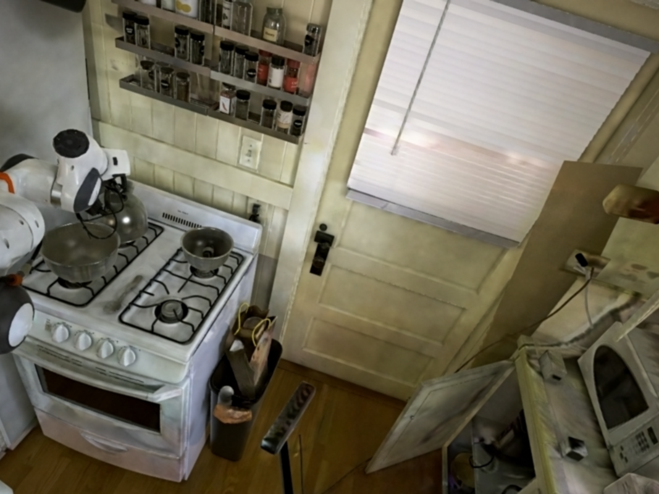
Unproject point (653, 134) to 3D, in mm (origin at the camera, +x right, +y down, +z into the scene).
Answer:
(912, -315, 1156)

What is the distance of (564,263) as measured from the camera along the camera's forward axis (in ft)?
4.684

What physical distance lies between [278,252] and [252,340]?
39.0cm

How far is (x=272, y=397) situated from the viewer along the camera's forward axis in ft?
7.127

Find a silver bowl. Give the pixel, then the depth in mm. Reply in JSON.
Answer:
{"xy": [193, 252], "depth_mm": 1487}

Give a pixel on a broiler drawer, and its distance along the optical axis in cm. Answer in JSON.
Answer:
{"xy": [75, 434], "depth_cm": 161.5}

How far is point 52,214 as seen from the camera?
1.478 m

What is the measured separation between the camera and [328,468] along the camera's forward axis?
6.443 ft

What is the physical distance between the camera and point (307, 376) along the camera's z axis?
230.7 cm

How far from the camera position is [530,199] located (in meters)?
1.451

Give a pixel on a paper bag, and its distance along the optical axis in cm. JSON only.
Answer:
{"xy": [249, 344], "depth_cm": 156.3}

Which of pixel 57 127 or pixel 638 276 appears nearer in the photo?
pixel 57 127

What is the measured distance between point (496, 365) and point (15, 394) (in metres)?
1.915

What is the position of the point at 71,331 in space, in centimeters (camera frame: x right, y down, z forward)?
(-76.6, 25.2, 124.1)

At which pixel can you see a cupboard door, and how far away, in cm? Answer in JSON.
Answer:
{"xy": [430, 400], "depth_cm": 162.8}

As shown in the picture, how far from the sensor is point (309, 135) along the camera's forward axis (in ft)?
4.556

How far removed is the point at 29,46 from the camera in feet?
3.760

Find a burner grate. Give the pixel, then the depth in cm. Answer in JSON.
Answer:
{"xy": [121, 270], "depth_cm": 139.8}

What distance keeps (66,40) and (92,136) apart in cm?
35.3

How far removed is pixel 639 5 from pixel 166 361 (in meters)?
1.648

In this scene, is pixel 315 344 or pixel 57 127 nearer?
pixel 57 127

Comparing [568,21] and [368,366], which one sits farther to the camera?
[368,366]

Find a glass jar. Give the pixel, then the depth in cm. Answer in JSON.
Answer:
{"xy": [239, 25], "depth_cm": 118.1}
